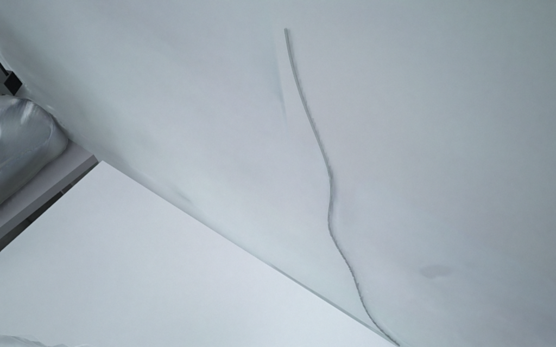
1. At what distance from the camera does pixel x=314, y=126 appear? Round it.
15 inches
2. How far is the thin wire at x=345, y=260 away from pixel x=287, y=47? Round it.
12 inches
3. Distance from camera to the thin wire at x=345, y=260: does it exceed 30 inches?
No
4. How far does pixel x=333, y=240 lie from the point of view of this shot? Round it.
20 inches
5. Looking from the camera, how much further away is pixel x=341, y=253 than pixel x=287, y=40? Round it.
8 inches
